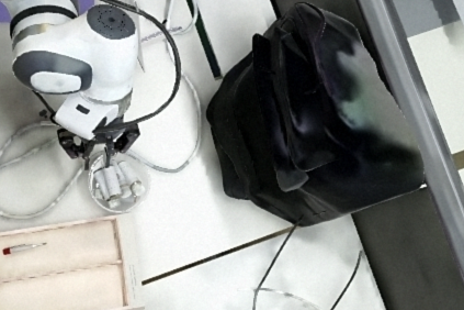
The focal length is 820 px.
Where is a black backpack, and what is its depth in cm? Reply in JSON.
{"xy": [294, 114], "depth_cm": 126.2}
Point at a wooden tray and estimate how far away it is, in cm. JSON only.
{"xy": [30, 281], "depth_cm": 152.0}
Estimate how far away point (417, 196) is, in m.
1.360
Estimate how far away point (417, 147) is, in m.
1.269
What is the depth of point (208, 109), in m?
1.637
